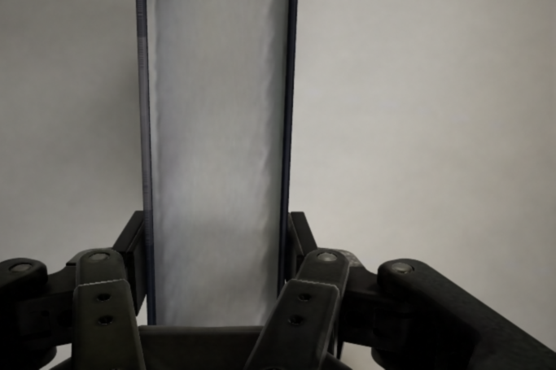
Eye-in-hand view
From the hand's current position, the point at (306, 71) is to the right.
From the hand's current position, the point at (60, 189) is to the left.
The depth of the point at (60, 189) is 416 mm.
Per the wrist feed, pointing the jaws at the point at (306, 71) needs a move up.
The point at (306, 71) sits 400 mm from the camera.
